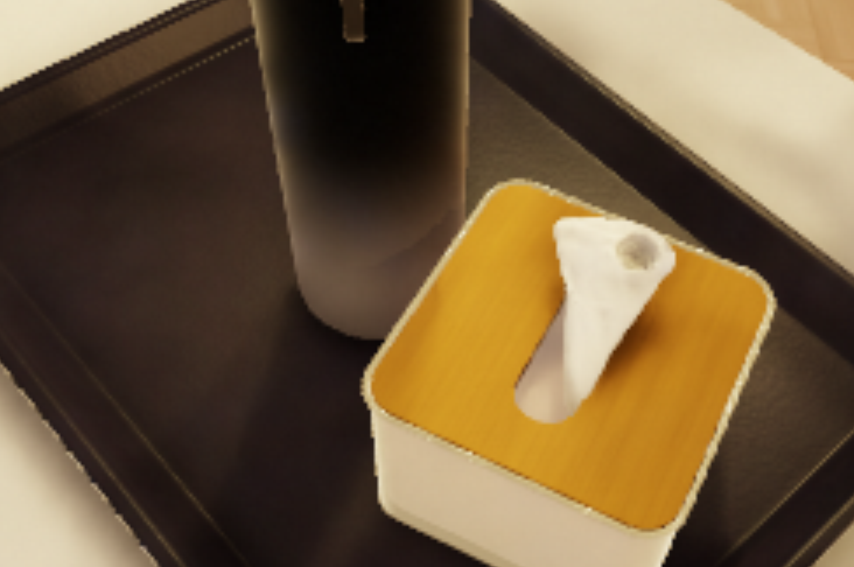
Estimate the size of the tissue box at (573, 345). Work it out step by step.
True span ≈ 13.8 cm
Edge pixels: (472, 555), (633, 222)
Span in pixels = √((633 − 472)² + (555 − 222)²) = 370 px
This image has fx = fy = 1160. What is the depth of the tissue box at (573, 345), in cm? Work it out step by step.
Distance = focal length × true span / span in pixels = 1160 × 13.8 / 370 = 43.3 cm
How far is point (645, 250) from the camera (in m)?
0.41
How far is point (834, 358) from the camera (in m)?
0.51
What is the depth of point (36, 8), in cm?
61.8
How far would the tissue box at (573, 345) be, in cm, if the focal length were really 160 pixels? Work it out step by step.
Distance = focal length × true span / span in pixels = 160 × 13.8 / 370 = 6.0 cm
